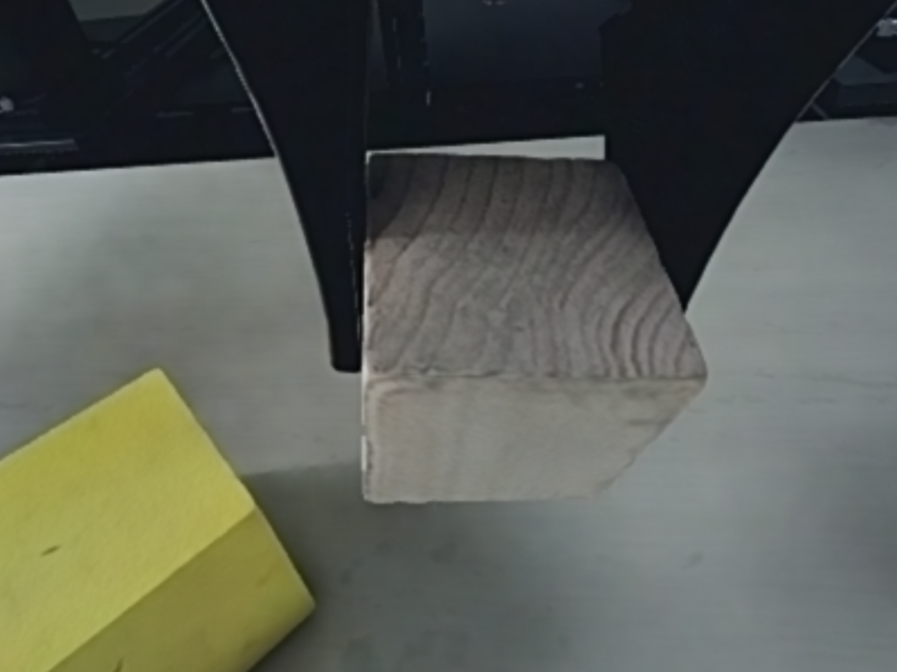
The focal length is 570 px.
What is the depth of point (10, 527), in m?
0.130
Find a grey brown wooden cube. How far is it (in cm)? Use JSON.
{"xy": [493, 396], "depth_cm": 8.1}
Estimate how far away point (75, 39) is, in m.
0.432
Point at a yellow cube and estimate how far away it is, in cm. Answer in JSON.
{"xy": [52, 571], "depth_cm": 12.1}
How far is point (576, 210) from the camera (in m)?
0.101
